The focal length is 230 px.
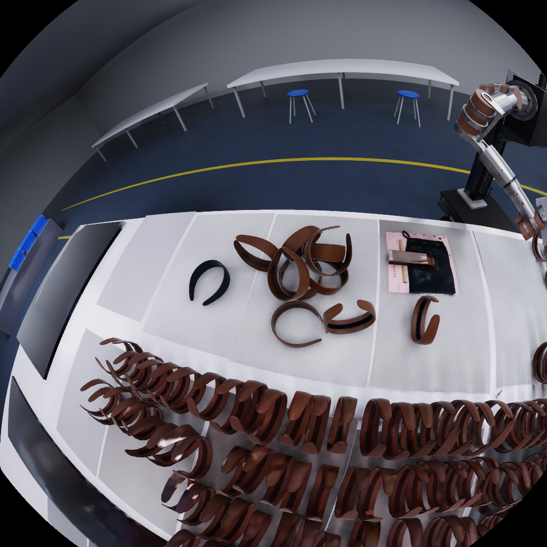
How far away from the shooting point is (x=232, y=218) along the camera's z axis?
92.1 centimetres

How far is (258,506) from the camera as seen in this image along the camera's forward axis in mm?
368

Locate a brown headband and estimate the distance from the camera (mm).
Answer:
(333, 311), 483 mm

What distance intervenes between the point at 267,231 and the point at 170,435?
0.71m

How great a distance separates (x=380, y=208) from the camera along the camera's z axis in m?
1.72

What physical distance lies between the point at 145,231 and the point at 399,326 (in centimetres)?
117.4

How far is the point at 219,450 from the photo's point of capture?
1.554 feet

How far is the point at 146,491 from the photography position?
1.341 feet

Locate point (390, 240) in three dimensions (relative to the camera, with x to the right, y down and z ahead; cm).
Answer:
(38.4, -10.9, 68.8)

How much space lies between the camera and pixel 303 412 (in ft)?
1.59

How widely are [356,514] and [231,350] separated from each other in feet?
1.71

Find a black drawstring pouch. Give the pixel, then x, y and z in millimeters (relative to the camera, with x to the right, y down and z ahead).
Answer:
[428, 283], at (455, 29, 576)

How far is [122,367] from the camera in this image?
64.8cm

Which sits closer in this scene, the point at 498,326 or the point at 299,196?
the point at 498,326

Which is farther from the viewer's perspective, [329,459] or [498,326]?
[498,326]

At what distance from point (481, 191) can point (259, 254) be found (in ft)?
4.79

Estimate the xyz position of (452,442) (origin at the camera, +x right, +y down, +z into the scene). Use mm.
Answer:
(343, 325, 263)

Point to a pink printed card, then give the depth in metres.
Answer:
(398, 278), 0.613 metres

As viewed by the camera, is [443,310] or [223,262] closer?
[443,310]

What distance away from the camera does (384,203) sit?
1.74m
